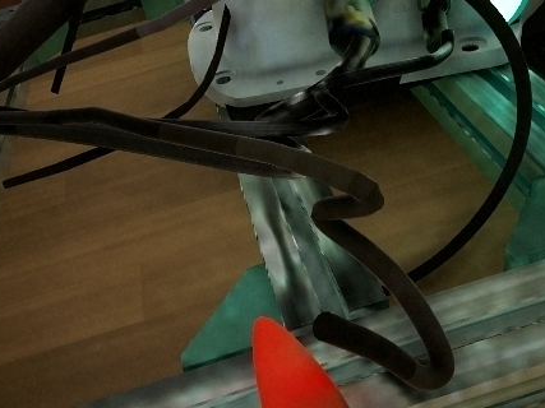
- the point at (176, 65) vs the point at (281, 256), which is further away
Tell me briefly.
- The point at (176, 65).
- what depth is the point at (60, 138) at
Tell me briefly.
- About 288 mm from the camera.
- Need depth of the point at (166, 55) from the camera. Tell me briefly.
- Roughly 487 mm from the viewpoint.
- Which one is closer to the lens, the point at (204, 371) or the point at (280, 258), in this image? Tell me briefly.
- The point at (204, 371) is closer.
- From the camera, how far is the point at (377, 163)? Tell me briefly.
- That's 319 mm.
